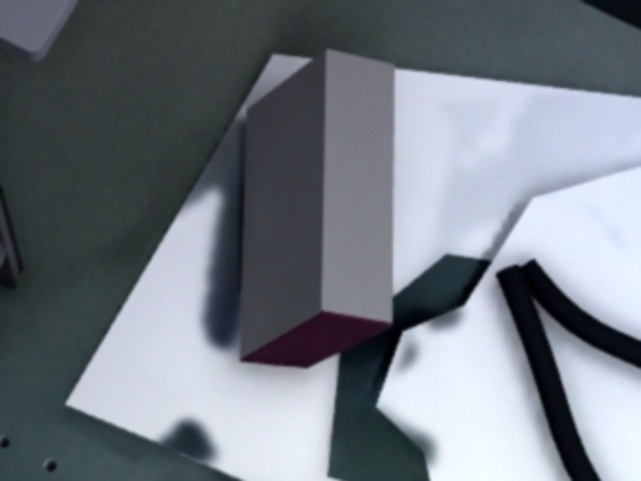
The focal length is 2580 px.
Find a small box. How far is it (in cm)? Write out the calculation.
Position in the image: (322, 198)
Endpoints: (315, 364), (324, 50)
Size in the image = √((324 - 315)² + (364 - 50)²) = 314 px
Real size ≈ 14.7 cm
Depth = focal length × real size / size in the image = 2580 × 14.7 / 314 = 120.8 cm
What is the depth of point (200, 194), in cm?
125.9
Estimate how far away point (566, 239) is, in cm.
124.1
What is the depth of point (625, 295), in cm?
123.5
